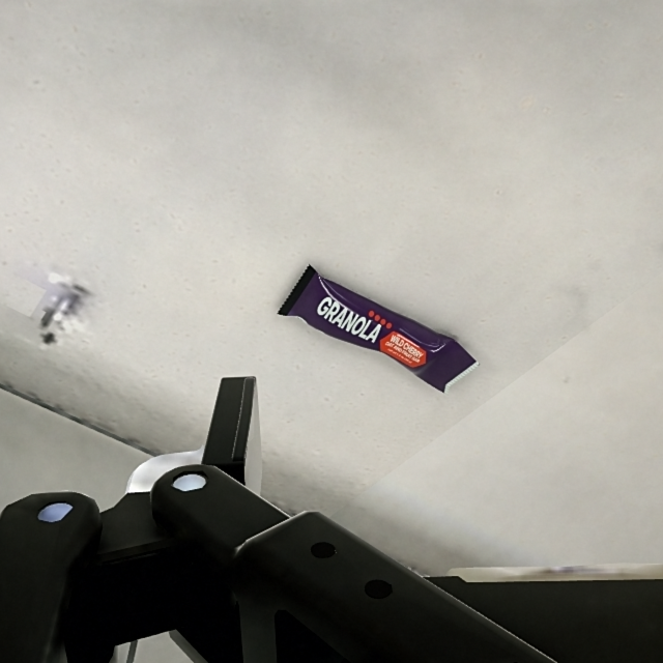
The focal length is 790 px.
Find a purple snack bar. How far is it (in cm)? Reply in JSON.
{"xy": [423, 359], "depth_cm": 55.0}
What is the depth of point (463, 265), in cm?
51.9
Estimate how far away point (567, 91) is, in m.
0.43
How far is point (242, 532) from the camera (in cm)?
10.2
